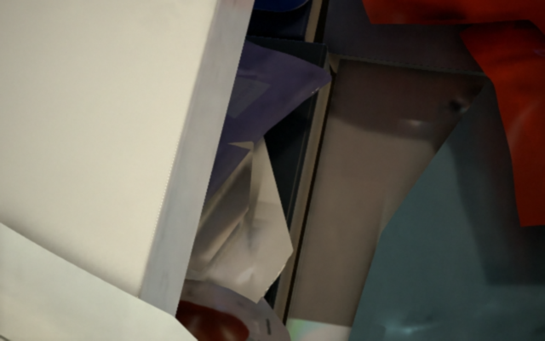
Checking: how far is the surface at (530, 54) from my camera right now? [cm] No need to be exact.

44

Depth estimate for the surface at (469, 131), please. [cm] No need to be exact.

48

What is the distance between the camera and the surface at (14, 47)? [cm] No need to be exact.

32

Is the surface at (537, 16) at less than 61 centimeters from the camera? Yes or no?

Yes

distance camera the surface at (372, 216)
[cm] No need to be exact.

48

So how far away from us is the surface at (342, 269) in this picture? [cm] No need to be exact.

47

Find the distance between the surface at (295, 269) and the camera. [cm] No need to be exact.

49

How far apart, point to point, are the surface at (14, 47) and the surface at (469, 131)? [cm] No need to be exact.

22

